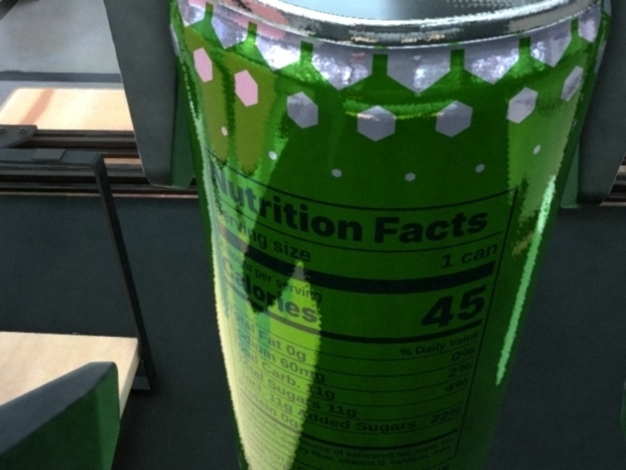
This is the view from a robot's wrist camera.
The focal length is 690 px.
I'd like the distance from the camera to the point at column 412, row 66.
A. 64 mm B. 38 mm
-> A
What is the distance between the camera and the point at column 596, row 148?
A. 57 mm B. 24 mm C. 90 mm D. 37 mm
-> C
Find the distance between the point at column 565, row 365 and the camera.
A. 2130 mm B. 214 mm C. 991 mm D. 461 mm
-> D
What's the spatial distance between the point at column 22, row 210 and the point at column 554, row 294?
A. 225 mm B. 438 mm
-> B
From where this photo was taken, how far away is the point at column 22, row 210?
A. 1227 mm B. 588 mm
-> B
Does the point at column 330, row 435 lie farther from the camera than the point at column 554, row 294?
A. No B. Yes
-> A
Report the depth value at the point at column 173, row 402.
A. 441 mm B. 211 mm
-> A
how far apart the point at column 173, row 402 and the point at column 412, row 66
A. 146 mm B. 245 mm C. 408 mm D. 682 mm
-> C
